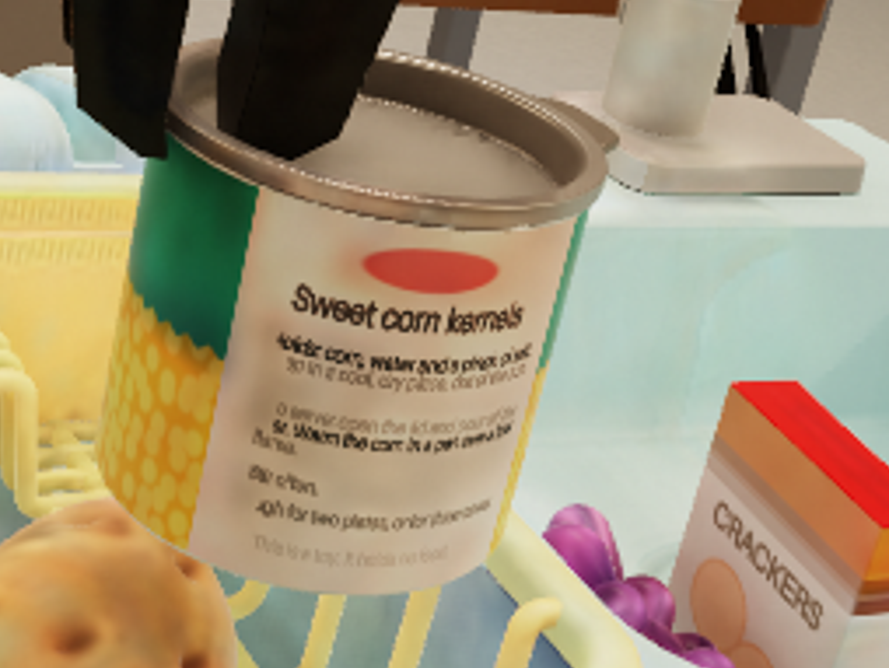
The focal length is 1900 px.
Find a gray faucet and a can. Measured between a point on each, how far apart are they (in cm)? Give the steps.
Gray faucet: pixel (652, 54), depth ≈ 49.0 cm
Can: pixel (362, 477), depth ≈ 24.1 cm
Gap in the image plane ≈ 10.1 cm
Depth gap = 49.0 - 24.1 = 24.9 cm
Total distance = √(gap in the image plane² + depth gap²) = √(10.1² + 24.9²) = 26.9 cm
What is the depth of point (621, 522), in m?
0.442
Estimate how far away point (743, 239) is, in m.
0.475
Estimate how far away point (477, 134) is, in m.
0.277
